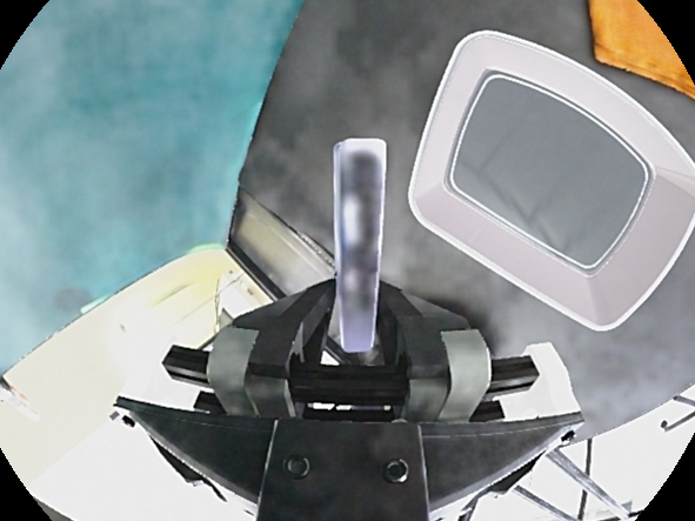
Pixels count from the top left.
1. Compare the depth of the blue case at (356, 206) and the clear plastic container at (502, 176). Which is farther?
the clear plastic container
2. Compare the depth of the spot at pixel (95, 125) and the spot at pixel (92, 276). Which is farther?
the spot at pixel (92, 276)
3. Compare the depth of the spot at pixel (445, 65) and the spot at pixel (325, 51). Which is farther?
the spot at pixel (325, 51)
